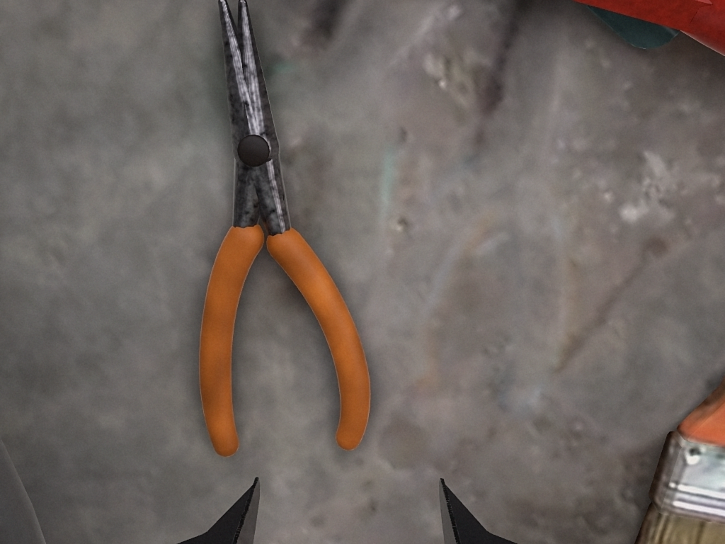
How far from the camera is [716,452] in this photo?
12.13 inches

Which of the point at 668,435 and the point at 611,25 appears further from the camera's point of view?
the point at 668,435

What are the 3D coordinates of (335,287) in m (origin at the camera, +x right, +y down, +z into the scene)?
(-0.010, 0.006, 0.297)

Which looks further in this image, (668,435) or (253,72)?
(668,435)

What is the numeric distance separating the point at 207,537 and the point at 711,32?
0.21m

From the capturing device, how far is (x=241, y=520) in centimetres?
16.2

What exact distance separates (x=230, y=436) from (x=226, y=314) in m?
0.05

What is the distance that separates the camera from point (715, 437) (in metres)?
0.31

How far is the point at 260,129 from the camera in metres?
0.27

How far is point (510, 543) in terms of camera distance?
15.1 cm

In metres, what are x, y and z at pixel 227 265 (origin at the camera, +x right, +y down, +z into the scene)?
(-0.047, -0.002, 0.288)

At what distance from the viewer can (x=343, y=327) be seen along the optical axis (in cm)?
29.6

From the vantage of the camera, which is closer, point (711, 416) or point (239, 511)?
point (239, 511)

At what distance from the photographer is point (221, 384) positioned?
0.30 m

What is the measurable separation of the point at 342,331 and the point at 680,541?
0.16m

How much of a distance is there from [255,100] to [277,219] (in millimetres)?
41

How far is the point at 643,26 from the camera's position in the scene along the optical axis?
276 mm
